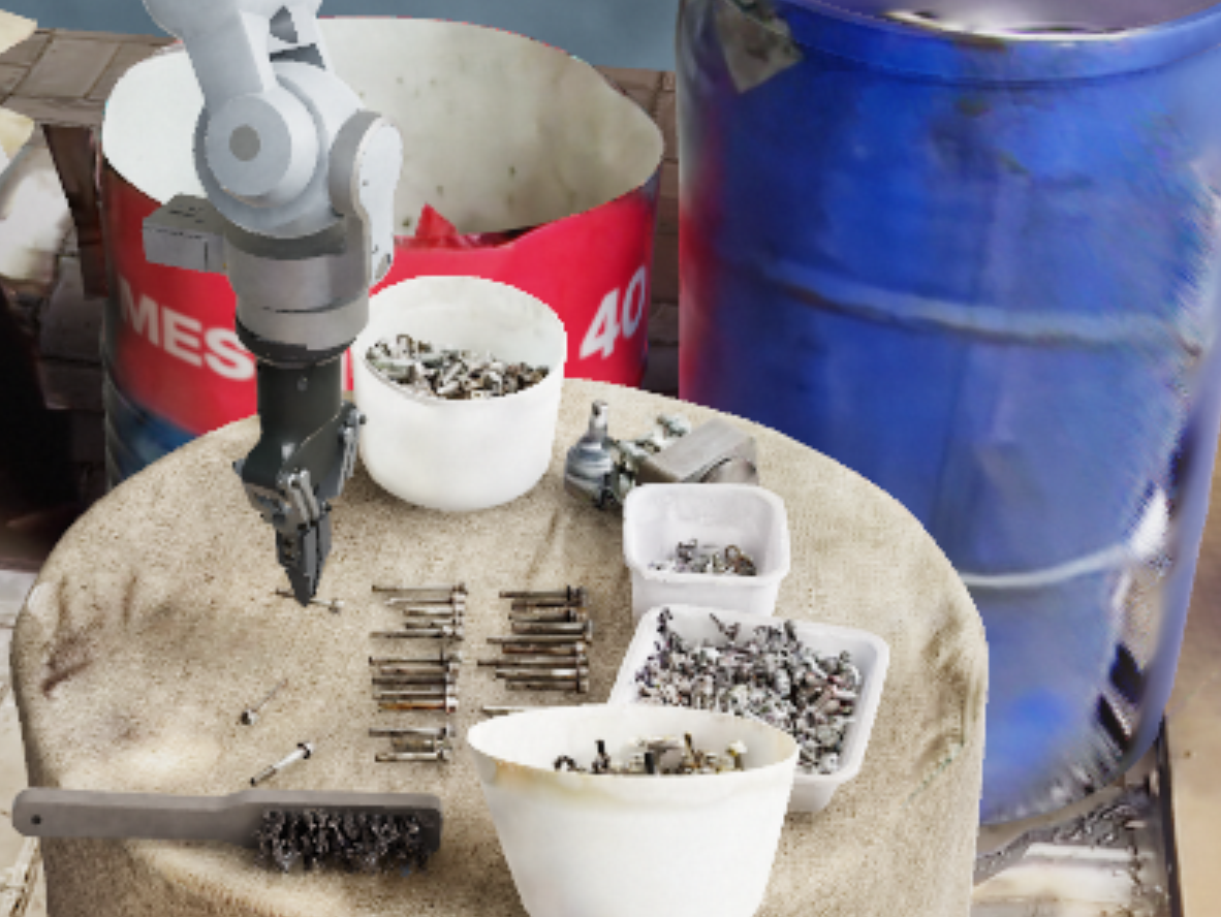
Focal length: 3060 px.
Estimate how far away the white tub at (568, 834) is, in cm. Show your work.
Actual span ≈ 15.0 cm
Opposite edges: (495, 830), (780, 830)
Span in pixels = 780 - 495 = 285 px
Distance = focal length × actual span / span in pixels = 3060 × 15.0 / 285 = 161.1 cm
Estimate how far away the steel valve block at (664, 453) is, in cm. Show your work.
Actual span ≈ 9.1 cm
Opposite edges: (613, 462), (755, 438)
Span in pixels = √((755 - 613)² + (462 - 438)²) = 144 px
Distance = focal length × actual span / span in pixels = 3060 × 9.1 / 144 = 193.4 cm
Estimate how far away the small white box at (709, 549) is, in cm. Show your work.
Actual span ≈ 10.2 cm
Opposite edges: (623, 557), (790, 542)
Span in pixels = √((790 - 623)² + (557 - 542)²) = 168 px
Distance = focal length × actual span / span in pixels = 3060 × 10.2 / 168 = 185.8 cm
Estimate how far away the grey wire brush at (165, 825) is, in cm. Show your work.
Actual span ≈ 23.4 cm
Opposite edges: (12, 820), (442, 836)
Span in pixels = √((442 - 12)² + (836 - 820)²) = 430 px
Distance = focal length × actual span / span in pixels = 3060 × 23.4 / 430 = 166.5 cm
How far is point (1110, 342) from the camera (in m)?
2.77
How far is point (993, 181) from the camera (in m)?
2.65
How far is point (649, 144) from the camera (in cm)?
318.5
